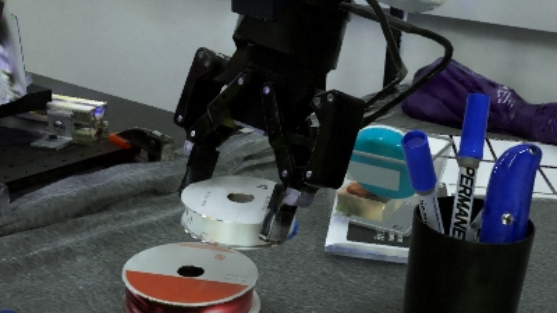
I want the one farther from the camera, the purple umbrella at x=507, y=107 or the black mug at x=482, y=303. Reply in plain English.
Answer: The purple umbrella is deeper.
What's the distance to the surface at x=354, y=305 from the camera position? I need it in millimetres. Reply in plain English.
Answer: 608 mm, roughly.
please estimate depth for the surface at x=504, y=107
I need it in millimetres. Reply in plain English.
Answer: Looks like 1098 mm.
The surface at x=64, y=11 or the surface at x=32, y=249, farther from camera? Reply in plain English.
Answer: My answer is the surface at x=64, y=11.
